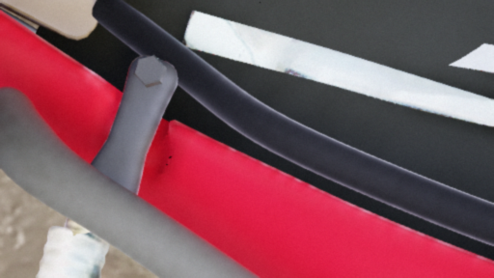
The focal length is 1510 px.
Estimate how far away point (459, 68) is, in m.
0.530
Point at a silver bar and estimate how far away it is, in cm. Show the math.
Position in the image: (343, 76)
Edge pixels: (337, 86), (346, 54)
Size in pixels = sqrt((346 - 337)**2 + (86 - 54)**2) = 33 px
Actual size ~ 1.2 cm
Depth = focal length * actual size / size in pixels = 1510 * 1.2 / 33 = 54.9 cm
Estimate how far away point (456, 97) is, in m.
0.526
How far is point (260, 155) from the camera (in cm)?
54.6
